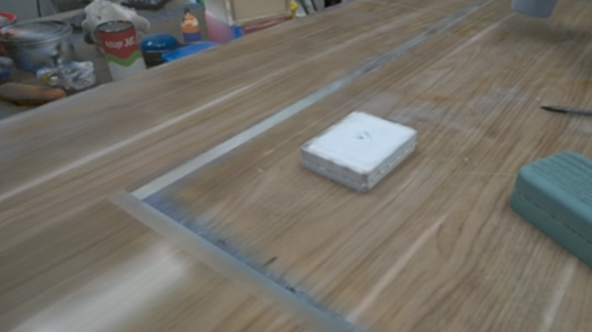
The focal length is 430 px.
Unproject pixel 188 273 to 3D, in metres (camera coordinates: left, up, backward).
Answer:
(0.081, -0.083, -0.331)

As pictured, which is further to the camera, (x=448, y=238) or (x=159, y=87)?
(x=159, y=87)

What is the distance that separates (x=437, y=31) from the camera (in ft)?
2.595

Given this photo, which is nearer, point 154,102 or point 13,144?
point 13,144

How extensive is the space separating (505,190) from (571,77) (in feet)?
1.072

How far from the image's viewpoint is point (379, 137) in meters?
0.435

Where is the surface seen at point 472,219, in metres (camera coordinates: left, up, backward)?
(-0.155, -0.047, -0.358)

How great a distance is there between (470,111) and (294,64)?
287 mm

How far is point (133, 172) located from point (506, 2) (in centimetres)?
88.9

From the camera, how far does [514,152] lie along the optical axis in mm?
441

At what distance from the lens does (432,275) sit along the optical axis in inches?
12.19

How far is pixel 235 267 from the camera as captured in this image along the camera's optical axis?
1.090ft

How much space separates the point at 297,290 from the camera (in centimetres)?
30.9

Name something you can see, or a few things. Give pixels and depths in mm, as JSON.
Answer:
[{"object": "teal green case", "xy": [549, 193], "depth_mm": 321}, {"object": "small white box", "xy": [369, 136], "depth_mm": 438}]

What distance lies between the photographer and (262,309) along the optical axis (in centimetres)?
29.7

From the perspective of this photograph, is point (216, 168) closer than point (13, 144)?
Yes

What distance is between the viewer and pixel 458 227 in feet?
1.153

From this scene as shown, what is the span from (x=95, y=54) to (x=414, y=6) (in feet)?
2.354
